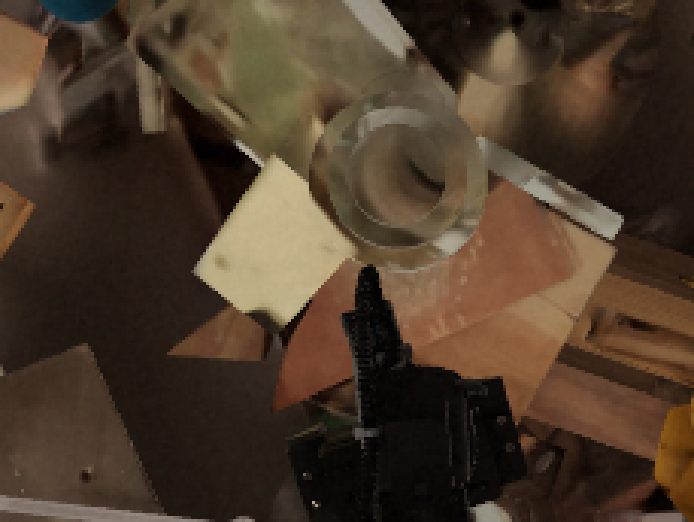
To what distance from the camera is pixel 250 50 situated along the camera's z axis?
227.9 cm

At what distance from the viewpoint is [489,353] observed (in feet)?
8.34

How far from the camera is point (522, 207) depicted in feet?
8.35

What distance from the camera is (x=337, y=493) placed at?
6.662 feet

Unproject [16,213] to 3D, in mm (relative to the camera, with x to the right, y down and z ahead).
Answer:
(-250, -36, 2487)

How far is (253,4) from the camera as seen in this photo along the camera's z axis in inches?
89.69

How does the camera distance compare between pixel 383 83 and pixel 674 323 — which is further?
pixel 674 323

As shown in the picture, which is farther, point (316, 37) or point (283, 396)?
point (283, 396)

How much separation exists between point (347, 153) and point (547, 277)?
36.9cm

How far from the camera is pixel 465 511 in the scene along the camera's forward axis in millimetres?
1902

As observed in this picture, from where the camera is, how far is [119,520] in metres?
2.43

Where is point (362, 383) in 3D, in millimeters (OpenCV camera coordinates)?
(9, 71, 1885)

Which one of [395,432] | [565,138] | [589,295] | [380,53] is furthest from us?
[565,138]

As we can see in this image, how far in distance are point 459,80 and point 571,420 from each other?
30.0 cm

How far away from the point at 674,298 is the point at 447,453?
869 mm

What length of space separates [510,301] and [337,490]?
538mm

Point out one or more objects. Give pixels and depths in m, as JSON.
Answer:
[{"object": "wooden board", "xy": [525, 356], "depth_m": 2.540}]

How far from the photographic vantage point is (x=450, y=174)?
87.01 inches
